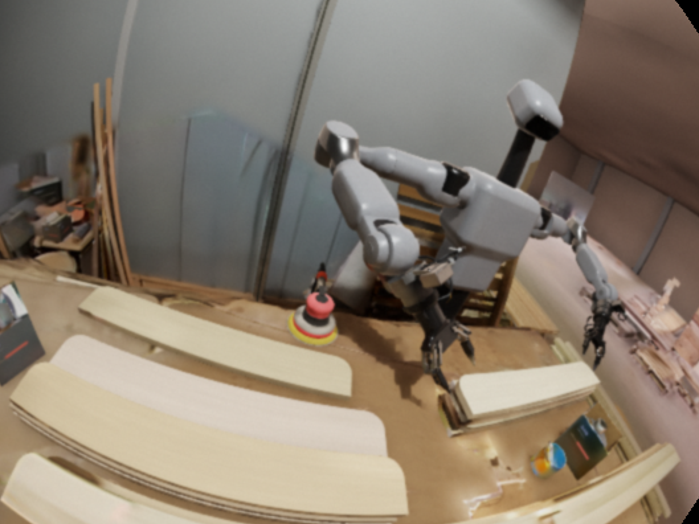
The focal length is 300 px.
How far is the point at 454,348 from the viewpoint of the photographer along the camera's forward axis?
2.618 feet

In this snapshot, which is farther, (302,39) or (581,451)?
(302,39)

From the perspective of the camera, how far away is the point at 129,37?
2.994 ft

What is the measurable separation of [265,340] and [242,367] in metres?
0.087

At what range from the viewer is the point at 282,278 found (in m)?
1.817

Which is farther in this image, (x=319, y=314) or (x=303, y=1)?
(x=303, y=1)

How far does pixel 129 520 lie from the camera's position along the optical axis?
7.35 inches

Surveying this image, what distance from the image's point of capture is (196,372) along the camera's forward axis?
0.491 metres

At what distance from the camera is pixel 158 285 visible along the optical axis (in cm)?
162.2

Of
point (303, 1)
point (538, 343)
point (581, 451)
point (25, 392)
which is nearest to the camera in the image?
point (25, 392)

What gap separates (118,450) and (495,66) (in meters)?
2.016

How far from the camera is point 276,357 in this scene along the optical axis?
568mm

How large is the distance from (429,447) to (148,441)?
490 mm

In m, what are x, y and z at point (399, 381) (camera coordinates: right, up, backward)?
(0.114, -0.266, -0.638)

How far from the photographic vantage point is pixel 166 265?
1.637 meters

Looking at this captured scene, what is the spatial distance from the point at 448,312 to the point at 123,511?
3.460ft

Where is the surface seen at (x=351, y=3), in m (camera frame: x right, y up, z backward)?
(0.040, 1.217, -1.067)

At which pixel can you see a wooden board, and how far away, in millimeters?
(481, 425), 534 millimeters
